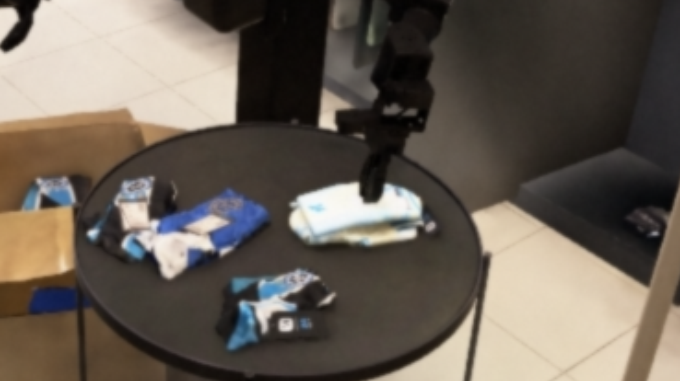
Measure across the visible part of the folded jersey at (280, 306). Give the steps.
Real span ~ 21.6 cm
Edges: (221, 316), (336, 298)
Span in pixels = sqrt((336 - 221)**2 + (316 - 298)**2) = 116 px
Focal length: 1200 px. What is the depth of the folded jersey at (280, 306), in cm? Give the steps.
Distance from the camera = focal length * real span / span in pixels = 1200 * 21.6 / 116 = 223.4 cm
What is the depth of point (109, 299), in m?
2.167
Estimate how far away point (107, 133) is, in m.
2.896
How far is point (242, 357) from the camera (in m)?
2.058
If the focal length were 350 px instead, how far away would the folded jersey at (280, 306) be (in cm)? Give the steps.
Distance from the camera = focal length * real span / span in pixels = 350 * 21.6 / 116 = 65.2 cm
